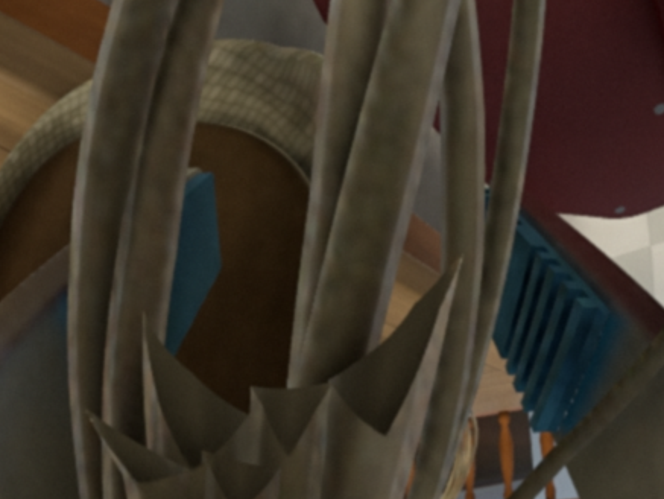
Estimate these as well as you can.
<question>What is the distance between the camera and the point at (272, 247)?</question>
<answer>6.2 inches</answer>
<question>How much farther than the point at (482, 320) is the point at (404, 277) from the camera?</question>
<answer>13.2 inches</answer>
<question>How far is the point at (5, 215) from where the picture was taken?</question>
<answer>6.4 inches</answer>
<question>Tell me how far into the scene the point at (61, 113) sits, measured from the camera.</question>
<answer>6.9 inches</answer>
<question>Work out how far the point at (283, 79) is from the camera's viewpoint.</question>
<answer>5.9 inches</answer>
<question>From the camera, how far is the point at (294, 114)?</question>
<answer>6.4 inches</answer>
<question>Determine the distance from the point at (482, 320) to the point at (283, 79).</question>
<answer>5.3 inches</answer>
